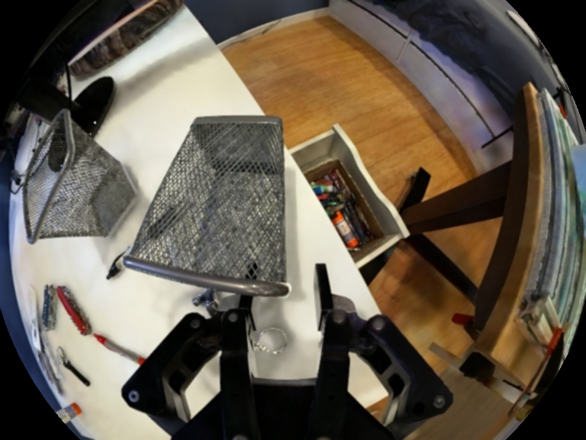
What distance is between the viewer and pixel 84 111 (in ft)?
0.634

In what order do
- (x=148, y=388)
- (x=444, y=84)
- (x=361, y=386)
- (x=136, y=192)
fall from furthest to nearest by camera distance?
(x=444, y=84) → (x=136, y=192) → (x=361, y=386) → (x=148, y=388)

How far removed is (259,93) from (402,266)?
1.186 m

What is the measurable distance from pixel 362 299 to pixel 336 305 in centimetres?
8.4

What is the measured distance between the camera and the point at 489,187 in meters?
0.293

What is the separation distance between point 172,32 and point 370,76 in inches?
48.49

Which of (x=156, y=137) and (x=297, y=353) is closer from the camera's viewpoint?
(x=297, y=353)

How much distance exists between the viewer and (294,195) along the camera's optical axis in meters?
0.186

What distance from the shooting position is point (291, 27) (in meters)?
1.155

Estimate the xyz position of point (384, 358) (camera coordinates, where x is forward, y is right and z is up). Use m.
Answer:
(0.083, 0.046, -0.070)

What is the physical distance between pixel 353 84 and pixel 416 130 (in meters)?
0.459

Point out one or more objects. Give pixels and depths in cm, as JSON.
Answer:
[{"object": "mesh pen holder", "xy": [120, 173], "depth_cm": 16.7}, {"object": "red pocket knife", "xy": [81, 318], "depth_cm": 15.3}, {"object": "big glue stick", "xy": [343, 226], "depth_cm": 50.8}]

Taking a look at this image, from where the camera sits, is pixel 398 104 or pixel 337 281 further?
pixel 398 104

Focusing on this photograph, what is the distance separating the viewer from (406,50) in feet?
2.948

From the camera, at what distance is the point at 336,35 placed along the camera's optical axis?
113.8 cm

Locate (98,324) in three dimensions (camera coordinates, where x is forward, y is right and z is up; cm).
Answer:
(16.4, -24.9, -13.4)

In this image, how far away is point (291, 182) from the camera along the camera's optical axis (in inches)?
7.41

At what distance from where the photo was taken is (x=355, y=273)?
0.176 metres
